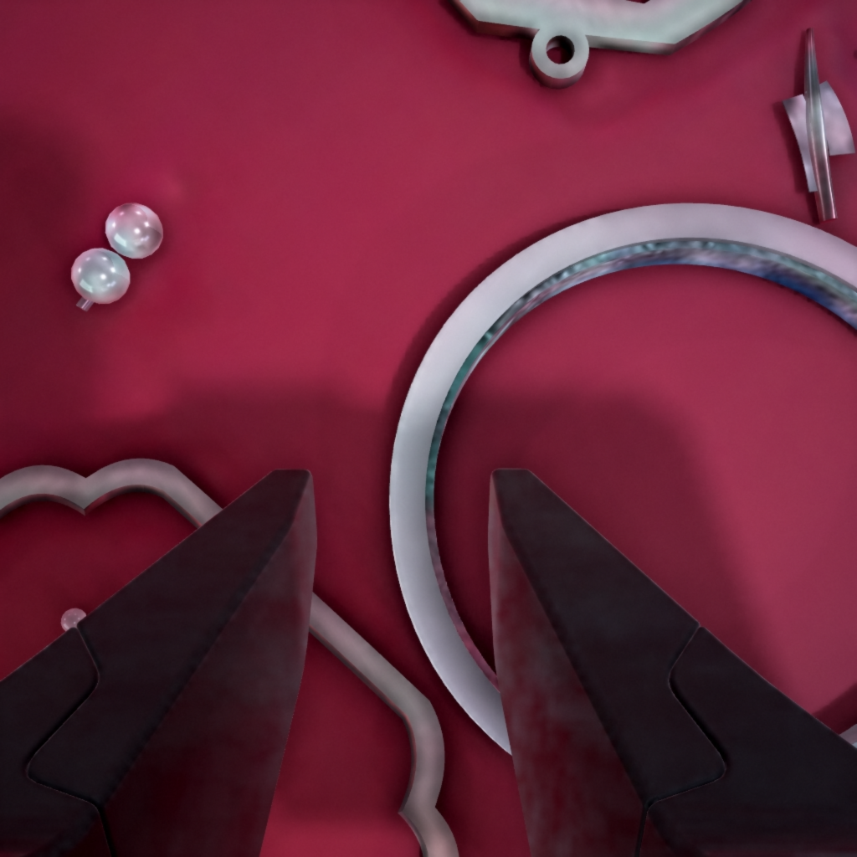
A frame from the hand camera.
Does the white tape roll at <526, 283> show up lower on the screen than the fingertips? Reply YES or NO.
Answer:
NO
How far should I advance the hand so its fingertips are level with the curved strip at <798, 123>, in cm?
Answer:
roughly 6.2 cm
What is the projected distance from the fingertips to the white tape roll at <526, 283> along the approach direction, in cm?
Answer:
roughly 4.2 cm
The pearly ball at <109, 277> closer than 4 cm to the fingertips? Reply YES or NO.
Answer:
NO
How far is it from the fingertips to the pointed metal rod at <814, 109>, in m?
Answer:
roughly 0.095 m
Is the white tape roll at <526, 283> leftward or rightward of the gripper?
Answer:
right
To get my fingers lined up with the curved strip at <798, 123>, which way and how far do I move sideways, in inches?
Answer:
right by 2.4 in
